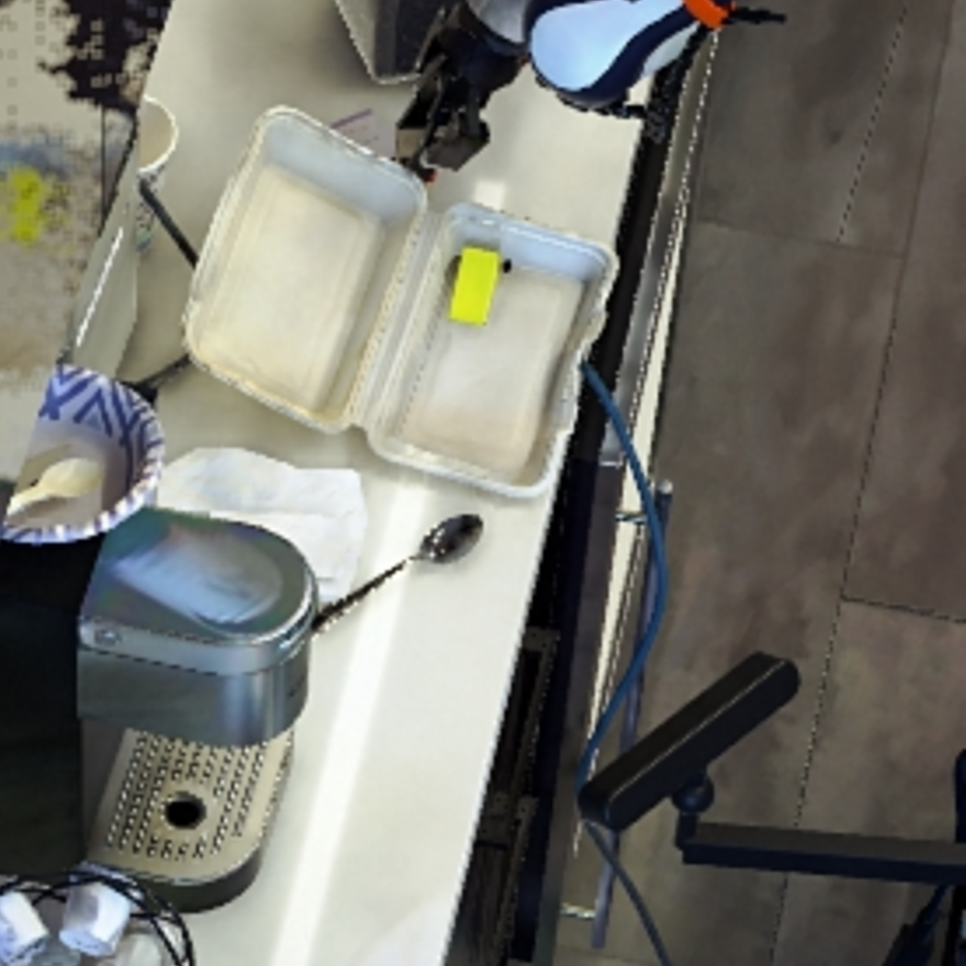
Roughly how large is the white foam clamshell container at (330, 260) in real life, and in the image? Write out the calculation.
Actual size ≈ 30.3 cm
Edges: (210, 228), (573, 383)
Apparent size = sqrt((573 - 210)^2 + (383 - 228)^2) = 395 px
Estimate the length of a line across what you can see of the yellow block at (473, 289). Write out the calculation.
Actual size ≈ 5.6 cm
Edges: (467, 321), (482, 252)
Apparent size = sqrt((482 - 467)^2 + (321 - 252)^2) = 71 px
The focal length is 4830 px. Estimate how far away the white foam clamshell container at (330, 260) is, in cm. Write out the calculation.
Depth = focal length * actual size / apparent size = 4830 * 30.3 / 395 = 370.5 cm
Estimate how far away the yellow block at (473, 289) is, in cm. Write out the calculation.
Depth = focal length * actual size / apparent size = 4830 * 5.6 / 71 = 381.0 cm
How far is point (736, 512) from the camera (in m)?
4.761
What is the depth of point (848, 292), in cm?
494.0
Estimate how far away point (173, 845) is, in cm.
340.8
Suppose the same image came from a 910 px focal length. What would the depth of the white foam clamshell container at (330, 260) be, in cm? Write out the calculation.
Depth = focal length * actual size / apparent size = 910 * 30.3 / 395 = 69.8 cm
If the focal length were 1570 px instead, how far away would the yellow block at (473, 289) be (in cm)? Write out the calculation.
Depth = focal length * actual size / apparent size = 1570 * 5.6 / 71 = 123.8 cm
